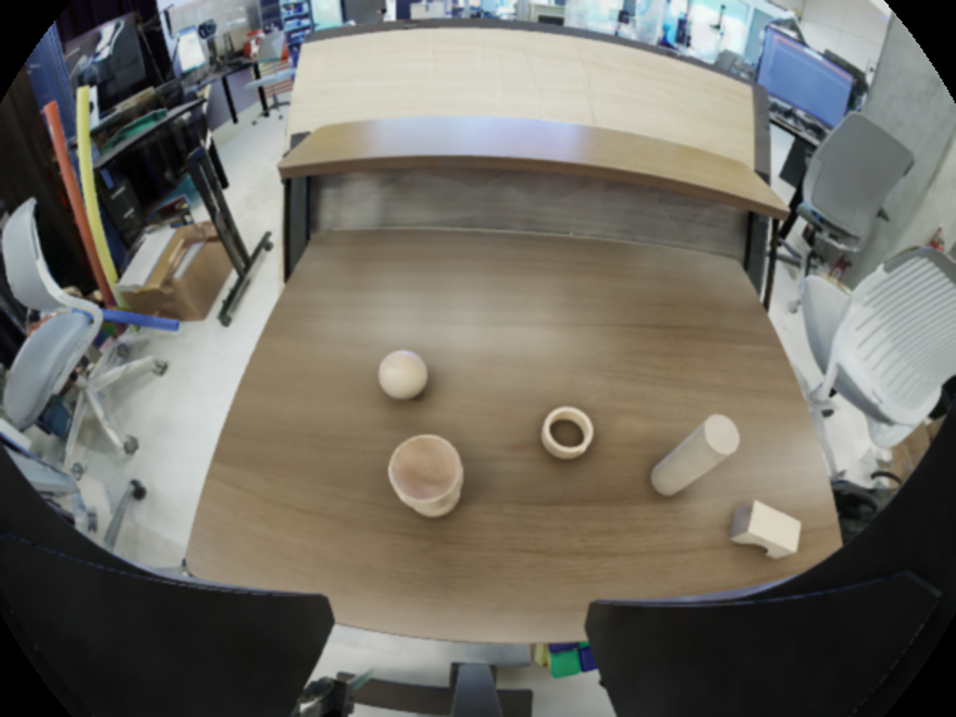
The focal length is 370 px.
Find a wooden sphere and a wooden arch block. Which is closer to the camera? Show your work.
Wooden sphere: at (408, 369), depth ≈ 29.4 cm
Wooden arch block: at (777, 539), depth ≈ 20.9 cm
Depths: 20.9 < 29.4
Answer: wooden arch block
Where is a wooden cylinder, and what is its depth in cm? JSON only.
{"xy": [719, 427], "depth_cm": 20.7}
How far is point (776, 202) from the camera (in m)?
0.333
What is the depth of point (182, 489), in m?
0.888
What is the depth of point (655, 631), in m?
0.049
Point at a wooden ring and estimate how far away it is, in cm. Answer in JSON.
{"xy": [554, 447], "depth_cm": 28.2}
